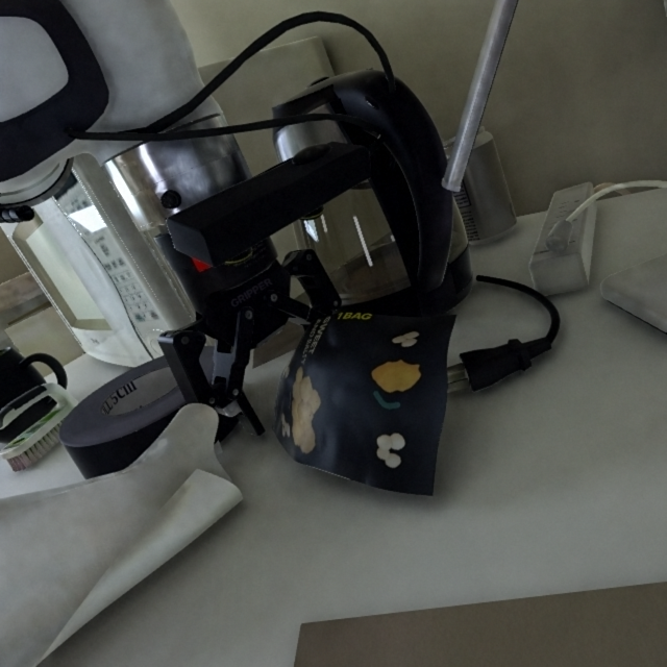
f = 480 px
How far does the camera sit from the black popcorn bag at (x=337, y=404)?
a. 27.8 centimeters
b. 18.6 centimeters
a
Measure how far the white napkin at (x=46, y=573) and the black popcorn bag at (x=337, y=404) are from each other.
a. 41.8 centimeters
b. 19.7 centimeters
b
camera to the spot at pixel (x=462, y=556) distance pls
a. 61.5 centimeters
b. 29.5 centimeters
c. 20.5 centimeters
d. 42.6 centimeters
c
what's the real distance the scrubbing brush at (x=31, y=444) to the spot at pixel (x=217, y=328)
a. 71.4 centimeters
b. 34.3 centimeters
c. 148.4 centimeters
d. 308.6 centimeters
b
